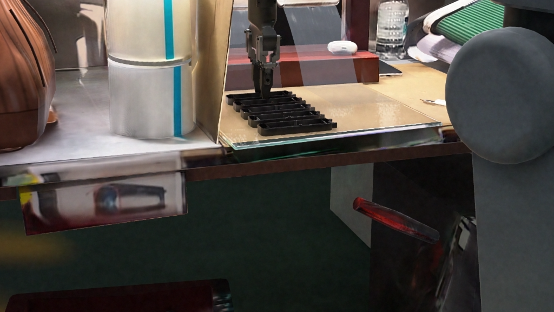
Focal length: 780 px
Quick one: depth of the white roll near <133, 88>?
1) 1.2 m 2) 2.1 m 3) 0.3 m 4) 0.6 m
-> 1) 1.2 m
Quick one: depth of pixel <369, 122>?
1) 1.3 m 2) 2.1 m
-> 1) 1.3 m
Quick one: depth of pixel <5, 121>?
1) 1.1 m 2) 0.7 m
-> 1) 1.1 m
Quick one: depth of the clear sheet near <334, 85>?
1) 0.8 m 2) 2.7 m 3) 1.5 m
-> 3) 1.5 m
Quick one: depth of pixel <188, 114>?
1) 1.2 m 2) 0.6 m
-> 1) 1.2 m
Quick one: depth of pixel <430, 286>?
1) 13.6 m 2) 1.6 m 3) 6.6 m 4) 3.3 m
-> 2) 1.6 m
what depth is pixel <499, 197> at
1) 3.7 m 2) 0.9 m 3) 0.4 m 4) 1.8 m
-> 2) 0.9 m
